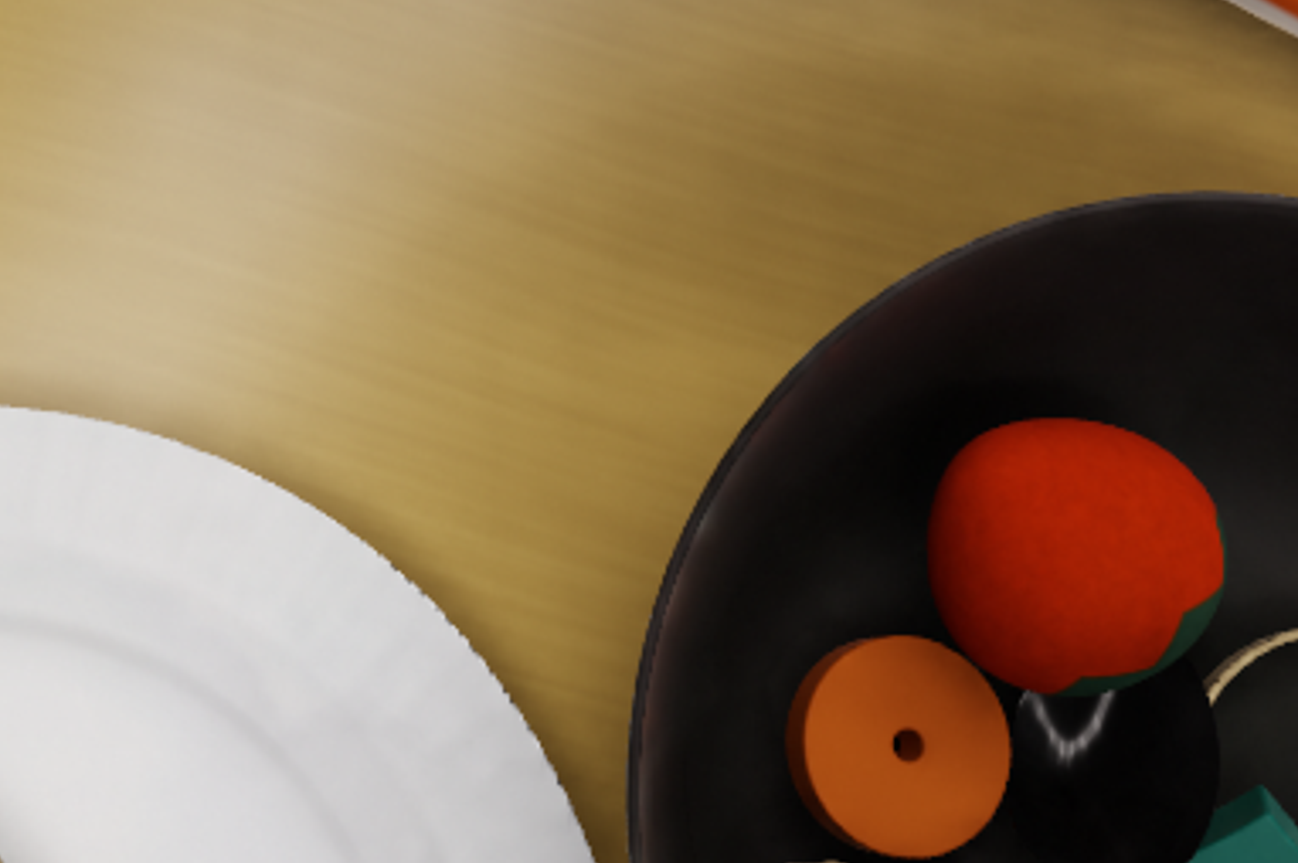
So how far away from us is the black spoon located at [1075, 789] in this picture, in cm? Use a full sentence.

The black spoon located at [1075, 789] has a depth from the camera of 28.5 cm.

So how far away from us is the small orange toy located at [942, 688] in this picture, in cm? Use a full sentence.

The small orange toy located at [942, 688] has a depth from the camera of 28.5 cm.

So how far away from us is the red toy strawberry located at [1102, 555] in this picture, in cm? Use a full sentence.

The red toy strawberry located at [1102, 555] has a depth from the camera of 25.5 cm.

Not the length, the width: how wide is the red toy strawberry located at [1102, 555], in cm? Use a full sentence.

The width of the red toy strawberry located at [1102, 555] is 4.3 cm.

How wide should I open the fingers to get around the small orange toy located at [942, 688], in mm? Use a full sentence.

The estimated width of the small orange toy located at [942, 688] is 36 mm.

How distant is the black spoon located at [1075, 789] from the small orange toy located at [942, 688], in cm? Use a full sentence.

The vector from the small orange toy located at [942, 688] to the black spoon located at [1075, 789] has a length of 2.7 cm.

